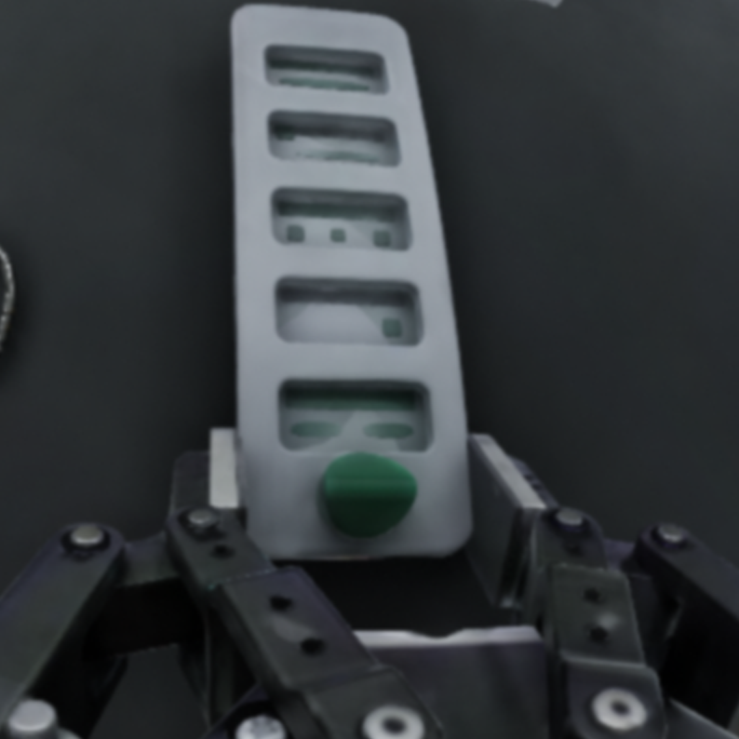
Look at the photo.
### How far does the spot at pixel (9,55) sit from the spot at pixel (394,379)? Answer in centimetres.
15.0 centimetres

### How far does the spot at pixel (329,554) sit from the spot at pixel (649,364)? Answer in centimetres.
10.7 centimetres

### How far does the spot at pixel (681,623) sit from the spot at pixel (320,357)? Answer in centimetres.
9.0 centimetres

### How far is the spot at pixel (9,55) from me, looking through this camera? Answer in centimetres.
19.9 centimetres

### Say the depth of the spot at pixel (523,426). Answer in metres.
0.189 metres

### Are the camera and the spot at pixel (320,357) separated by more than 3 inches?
yes

